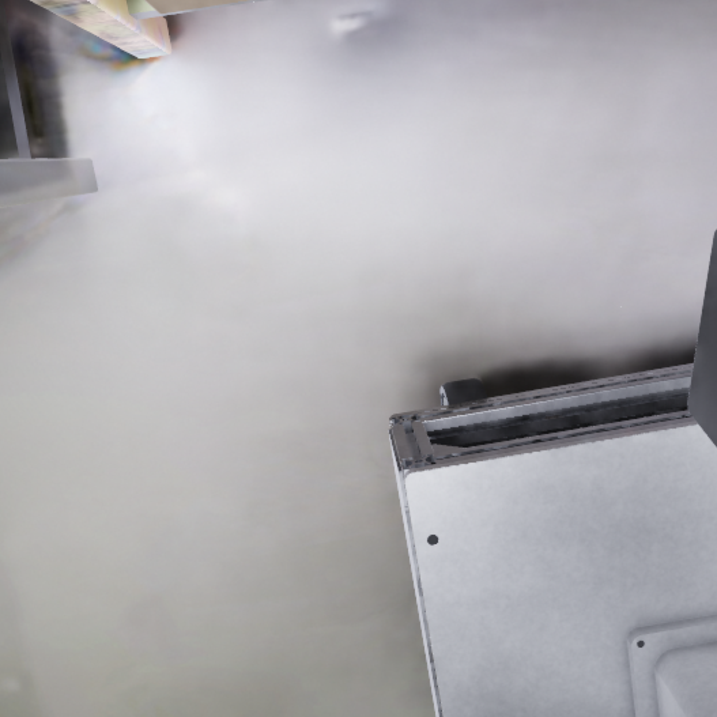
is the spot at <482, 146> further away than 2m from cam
No.
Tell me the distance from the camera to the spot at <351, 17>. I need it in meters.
1.055
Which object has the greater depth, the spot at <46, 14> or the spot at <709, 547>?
spot at <46, 14>
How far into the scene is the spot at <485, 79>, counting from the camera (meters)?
1.075
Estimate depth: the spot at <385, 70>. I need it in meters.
1.069
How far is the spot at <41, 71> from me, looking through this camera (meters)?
1.054
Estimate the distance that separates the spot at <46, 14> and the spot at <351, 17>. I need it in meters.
0.344
